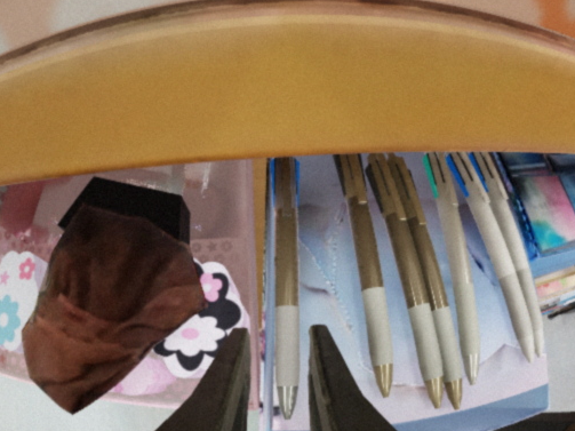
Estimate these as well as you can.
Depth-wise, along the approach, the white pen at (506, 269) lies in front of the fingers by 4 cm.
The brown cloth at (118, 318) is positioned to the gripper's left.
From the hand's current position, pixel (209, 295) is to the left.
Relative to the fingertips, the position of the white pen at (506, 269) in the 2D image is higher.
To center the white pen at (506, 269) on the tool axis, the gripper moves 12 cm right and 1 cm down.
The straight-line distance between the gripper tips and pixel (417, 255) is 9 cm.
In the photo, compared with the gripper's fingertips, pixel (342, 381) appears lower.
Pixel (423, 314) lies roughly 7 cm from the fingertips.
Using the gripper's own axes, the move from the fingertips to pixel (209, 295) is 4 cm left, 6 cm down and 7 cm forward.
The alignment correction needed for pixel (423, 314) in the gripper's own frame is 7 cm right and 2 cm down.
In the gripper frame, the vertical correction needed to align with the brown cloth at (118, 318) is 4 cm down.
